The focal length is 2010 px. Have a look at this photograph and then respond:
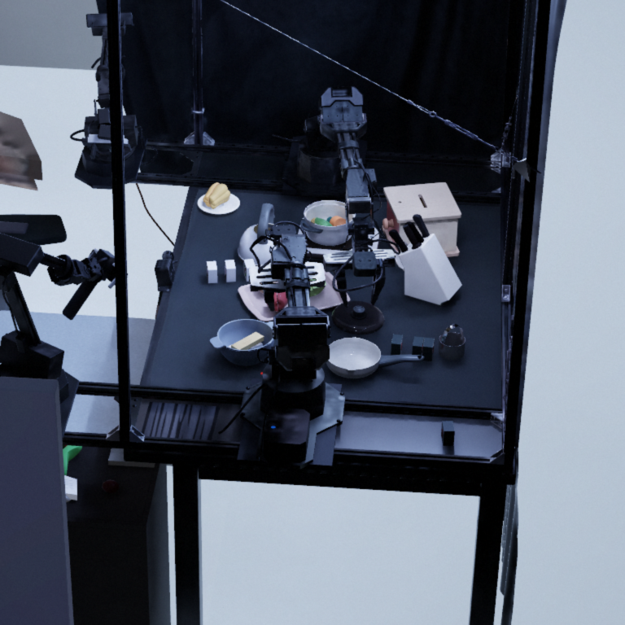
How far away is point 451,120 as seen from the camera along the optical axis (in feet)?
15.883

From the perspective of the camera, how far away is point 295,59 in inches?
190.07

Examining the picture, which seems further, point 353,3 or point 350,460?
point 353,3

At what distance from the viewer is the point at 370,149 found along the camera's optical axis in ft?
16.209

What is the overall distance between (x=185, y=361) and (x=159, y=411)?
0.586ft

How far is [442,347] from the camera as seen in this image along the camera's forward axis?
4200 millimetres

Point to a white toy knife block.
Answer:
(423, 270)

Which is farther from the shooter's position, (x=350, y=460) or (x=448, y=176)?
(x=448, y=176)

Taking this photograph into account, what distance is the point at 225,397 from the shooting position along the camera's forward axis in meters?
4.058

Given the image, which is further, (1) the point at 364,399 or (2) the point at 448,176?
(2) the point at 448,176

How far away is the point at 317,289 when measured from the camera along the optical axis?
4.397 m

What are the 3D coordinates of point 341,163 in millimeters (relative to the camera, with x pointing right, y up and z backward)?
(62, 317, -4293)

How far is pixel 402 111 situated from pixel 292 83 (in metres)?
0.274

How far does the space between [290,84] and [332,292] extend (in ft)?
2.232

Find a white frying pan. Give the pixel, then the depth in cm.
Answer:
[364,364], 418.4 cm

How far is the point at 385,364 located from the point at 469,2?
1002 mm

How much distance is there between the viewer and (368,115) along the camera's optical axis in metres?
4.889

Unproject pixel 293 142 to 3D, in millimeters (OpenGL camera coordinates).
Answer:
(-47, 416, -4919)

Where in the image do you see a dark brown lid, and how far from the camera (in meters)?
[366, 312], 4.322 meters

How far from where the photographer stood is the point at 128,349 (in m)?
3.811
